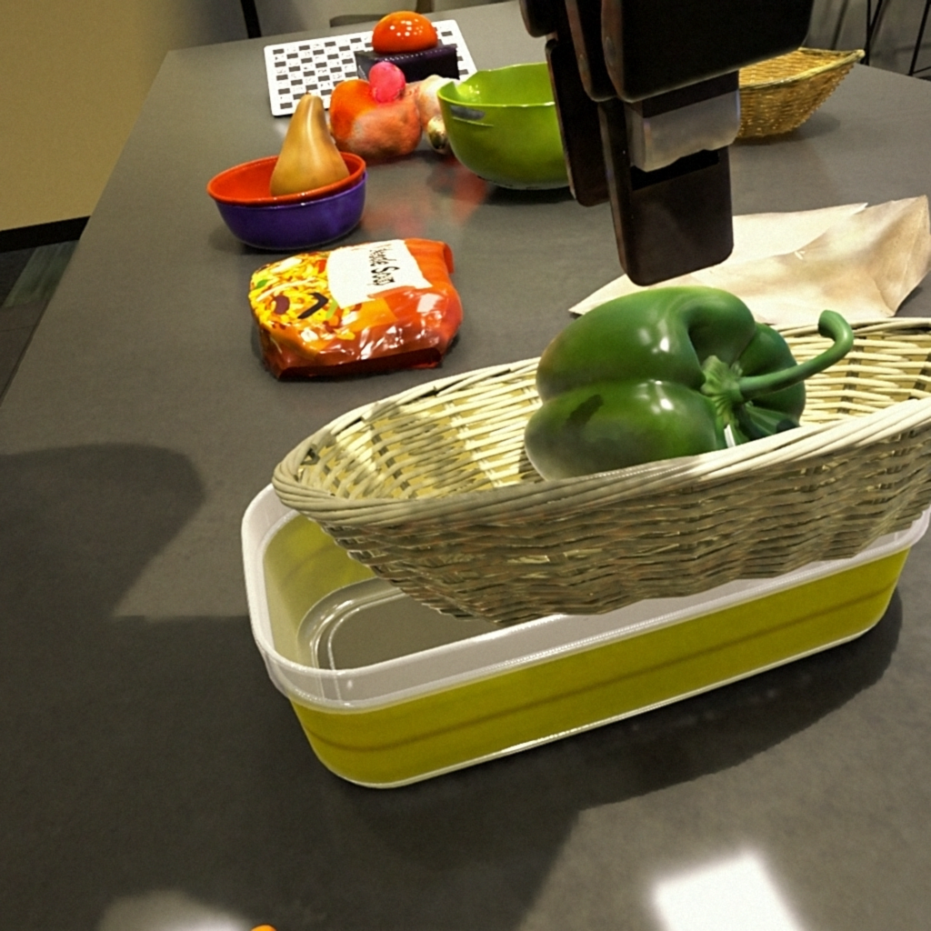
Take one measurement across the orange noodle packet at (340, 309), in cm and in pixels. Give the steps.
Actual size ≈ 13.3 cm
Edges: (251, 318), (459, 299)
Size in the image = √((459 − 251)² + (318 − 299)²) = 209 px
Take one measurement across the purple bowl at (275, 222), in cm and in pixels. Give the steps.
Actual size ≈ 11.8 cm
Edges: (229, 229), (364, 203)
Size in the image = √((364 − 229)² + (229 − 203)²) = 137 px
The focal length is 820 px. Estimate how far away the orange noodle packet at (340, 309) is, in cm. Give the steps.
Depth = focal length × actual size ÷ size in the image = 820 × 13.3 ÷ 209 = 52.2 cm
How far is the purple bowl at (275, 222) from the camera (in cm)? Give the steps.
Depth = focal length × actual size ÷ size in the image = 820 × 11.8 ÷ 137 = 70.6 cm
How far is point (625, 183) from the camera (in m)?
0.152
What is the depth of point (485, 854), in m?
0.254
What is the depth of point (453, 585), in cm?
21.4
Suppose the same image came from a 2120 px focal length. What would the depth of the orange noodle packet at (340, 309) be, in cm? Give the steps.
Depth = focal length × actual size ÷ size in the image = 2120 × 13.3 ÷ 209 = 134.9 cm
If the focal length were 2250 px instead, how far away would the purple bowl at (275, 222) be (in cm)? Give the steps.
Depth = focal length × actual size ÷ size in the image = 2250 × 11.8 ÷ 137 = 193.8 cm
